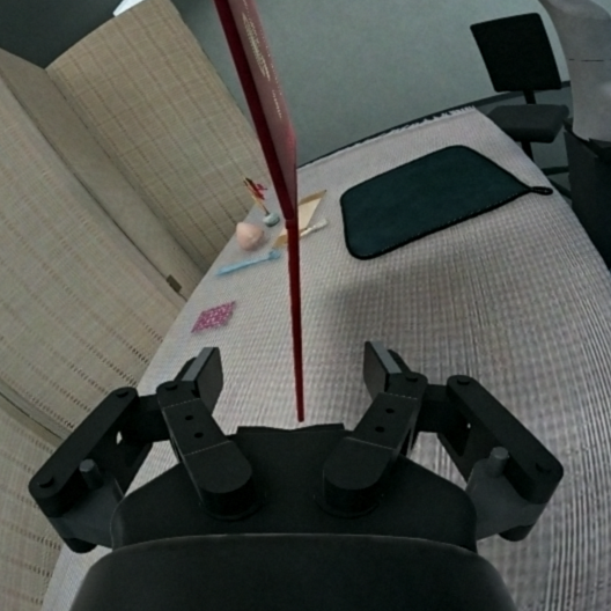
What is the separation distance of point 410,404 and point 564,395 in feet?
0.667

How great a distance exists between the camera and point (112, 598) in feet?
0.062

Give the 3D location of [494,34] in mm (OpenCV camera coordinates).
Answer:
(958, -1386, 1014)

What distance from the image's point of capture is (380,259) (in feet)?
1.423

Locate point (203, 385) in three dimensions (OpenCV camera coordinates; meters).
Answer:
(-0.041, 0.032, 0.120)

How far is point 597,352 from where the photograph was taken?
0.187 metres

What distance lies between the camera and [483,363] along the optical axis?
248 mm

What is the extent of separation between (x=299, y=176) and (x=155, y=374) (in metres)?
0.736

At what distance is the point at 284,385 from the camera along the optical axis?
1.175 ft

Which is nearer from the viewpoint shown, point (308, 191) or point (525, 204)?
point (525, 204)

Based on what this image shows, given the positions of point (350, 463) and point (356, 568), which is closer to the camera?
point (356, 568)

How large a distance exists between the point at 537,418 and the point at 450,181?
420 millimetres

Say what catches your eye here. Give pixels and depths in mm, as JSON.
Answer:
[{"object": "pink egg-shaped sponge", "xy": [252, 235], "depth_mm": 682}, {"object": "red certificate booklet", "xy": [245, 54], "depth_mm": 88}, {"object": "office chair", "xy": [513, 53], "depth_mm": 1031}, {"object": "pink patterned card", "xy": [216, 316], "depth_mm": 561}]

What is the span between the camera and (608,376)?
0.169m

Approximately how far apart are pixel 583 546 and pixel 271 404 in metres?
0.326

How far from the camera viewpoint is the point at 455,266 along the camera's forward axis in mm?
348

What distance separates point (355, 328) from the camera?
1.198 feet

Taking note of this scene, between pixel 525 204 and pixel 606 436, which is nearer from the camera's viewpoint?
pixel 606 436
